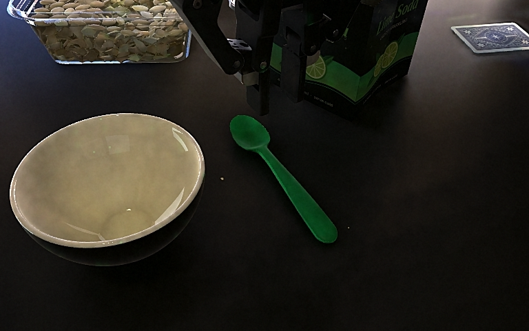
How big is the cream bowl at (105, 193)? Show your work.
True size ≈ 11.2 cm
Opposite edges: (9, 189), (203, 189)
Size in pixels = 203 - 9 = 194 px
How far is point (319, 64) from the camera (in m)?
0.41
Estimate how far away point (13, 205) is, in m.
0.26
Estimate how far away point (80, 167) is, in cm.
32.1
